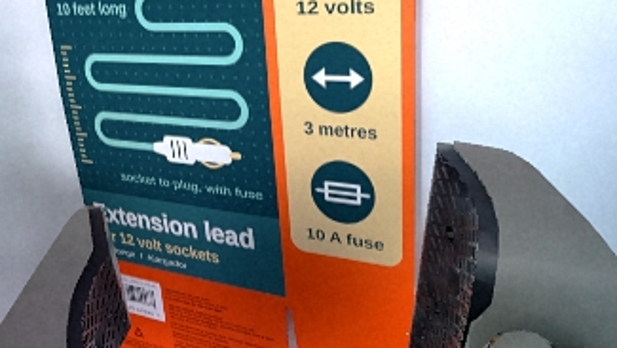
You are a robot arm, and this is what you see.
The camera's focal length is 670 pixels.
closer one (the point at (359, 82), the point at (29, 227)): the point at (359, 82)
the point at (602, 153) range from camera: 8 inches
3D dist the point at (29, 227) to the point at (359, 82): 8 inches
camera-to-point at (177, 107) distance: 10 inches
